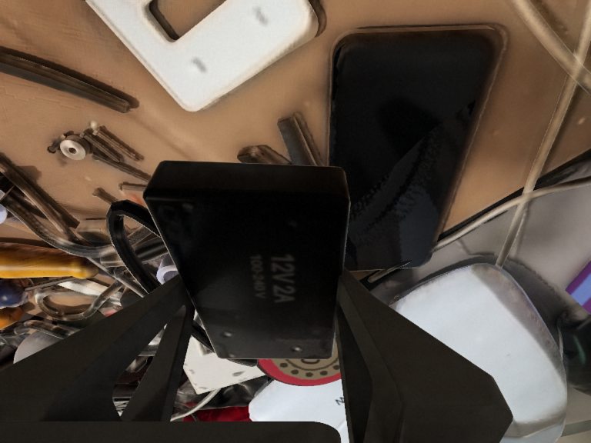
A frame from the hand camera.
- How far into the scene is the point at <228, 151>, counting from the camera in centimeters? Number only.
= 20.5
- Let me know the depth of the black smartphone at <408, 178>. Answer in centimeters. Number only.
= 20.4
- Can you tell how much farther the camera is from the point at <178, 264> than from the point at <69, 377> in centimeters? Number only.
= 4.7
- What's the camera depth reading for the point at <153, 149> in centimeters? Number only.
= 20.5
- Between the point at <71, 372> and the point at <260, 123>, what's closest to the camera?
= point at <71, 372>
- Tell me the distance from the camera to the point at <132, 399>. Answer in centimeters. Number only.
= 11.2
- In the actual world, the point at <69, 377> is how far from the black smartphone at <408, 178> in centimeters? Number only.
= 18.4
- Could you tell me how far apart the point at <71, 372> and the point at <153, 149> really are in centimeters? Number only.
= 15.8
